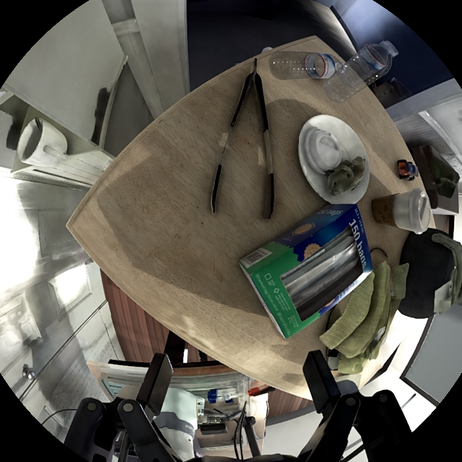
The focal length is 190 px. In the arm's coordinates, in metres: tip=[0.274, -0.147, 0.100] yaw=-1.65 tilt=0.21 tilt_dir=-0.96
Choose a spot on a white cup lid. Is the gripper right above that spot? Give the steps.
White cup lid: at (320, 160)
Going straight down, the gripper lands at: (215, 272)
Offset right in the image ≈ 0.169 m
Offset up in the image ≈ 0.182 m
Image right, in the arm's axes = (cos(yaw), sin(yaw)) = (cos(-1.65), sin(-1.65)) = (-0.079, -0.997)
Image up, in the arm's axes = (-sin(yaw), cos(yaw)) = (0.997, -0.079)
Move = offset right * image right + offset up * image up = 0.169 * (-0.079, -0.997) + 0.182 * (0.997, -0.079) = (0.168, -0.183) m
Goal = tip + move = (0.274, -0.147) + (0.168, -0.183) = (0.442, -0.330) m
Length of the move = sqrt(0.168^2 + (-0.183)^2) = 0.248 m
Lined up (within 0.02 m)? 0.248 >= 0.02, so no
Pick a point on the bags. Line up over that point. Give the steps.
Bags: at (349, 251)
Going straight down, the gripper lands at: (215, 272)
Offset right in the image ≈ 0.213 m
Offset up in the image ≈ 0.034 m
Image right, in the arm's axes = (cos(yaw), sin(yaw)) = (cos(-1.65), sin(-1.65)) = (-0.079, -0.997)
Image up, in the arm's axes = (-sin(yaw), cos(yaw)) = (0.997, -0.079)
Move = offset right * image right + offset up * image up = 0.213 * (-0.079, -0.997) + 0.034 * (0.997, -0.079) = (0.017, -0.215) m
Goal = tip + move = (0.274, -0.147) + (0.017, -0.215) = (0.291, -0.362) m
Length of the move = sqrt(0.017^2 + (-0.215)^2) = 0.216 m
Lined up already (within 0.02 m)? 0.216 >= 0.02, so no
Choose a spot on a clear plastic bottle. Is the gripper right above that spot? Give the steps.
Clear plastic bottle: at (287, 70)
Going straight down, the gripper lands at: (215, 272)
Offset right in the image ≈ 0.119 m
Offset up in the image ≈ 0.355 m
Image right, in the arm's axes = (cos(yaw), sin(yaw)) = (cos(-1.65), sin(-1.65)) = (-0.079, -0.997)
Image up, in the arm's axes = (-sin(yaw), cos(yaw)) = (0.997, -0.079)
Move = offset right * image right + offset up * image up = 0.119 * (-0.079, -0.997) + 0.355 * (0.997, -0.079) = (0.345, -0.147) m
Goal = tip + move = (0.274, -0.147) + (0.345, -0.147) = (0.619, -0.294) m
Length of the move = sqrt(0.345^2 + (-0.147)^2) = 0.375 m
Lined up (within 0.02 m)? 0.375 >= 0.02, so no
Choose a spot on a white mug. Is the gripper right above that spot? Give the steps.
White mug: at (50, 145)
Going straight down, the gripper lands at: (215, 272)
Offset right in the image ≈ -0.334 m
Offset up in the image ≈ 0.235 m
Image right, in the arm's axes = (cos(yaw), sin(yaw)) = (cos(-1.65), sin(-1.65)) = (-0.079, -0.997)
Image up, in the arm's axes = (-sin(yaw), cos(yaw)) = (0.997, -0.079)
Move = offset right * image right + offset up * image up = -0.334 * (-0.079, -0.997) + 0.235 * (0.997, -0.079) = (0.261, 0.314) m
Goal = tip + move = (0.274, -0.147) + (0.261, 0.314) = (0.535, 0.167) m
Length of the move = sqrt(0.261^2 + 0.314^2) = 0.408 m
Lined up (within 0.02 m)? 0.408 >= 0.02, so no
